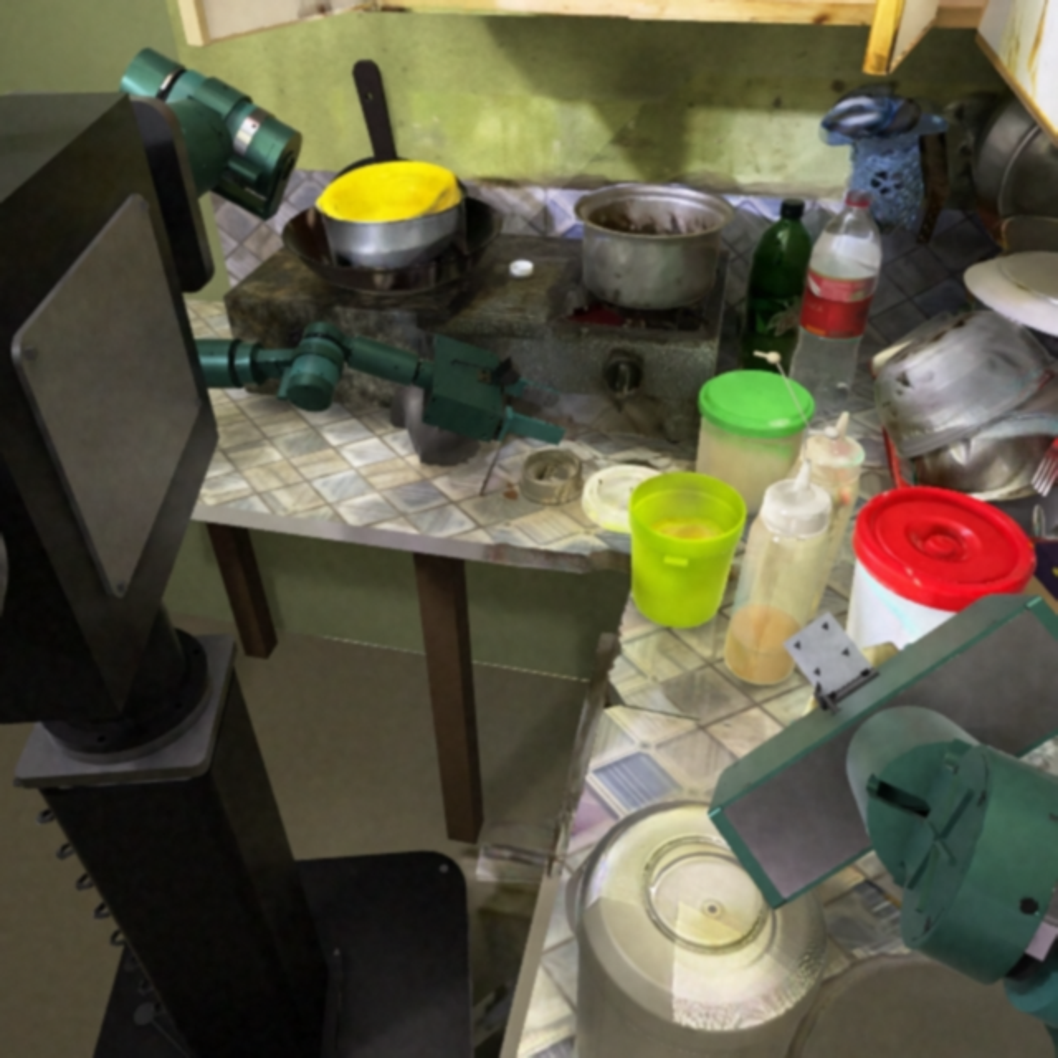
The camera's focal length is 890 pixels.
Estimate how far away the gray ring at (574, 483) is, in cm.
117.2
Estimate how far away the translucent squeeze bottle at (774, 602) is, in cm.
84.3
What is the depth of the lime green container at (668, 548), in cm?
98.2
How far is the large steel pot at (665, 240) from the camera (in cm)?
116.5
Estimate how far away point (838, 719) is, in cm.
35.7
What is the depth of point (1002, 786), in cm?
19.5
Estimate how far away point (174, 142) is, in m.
0.69
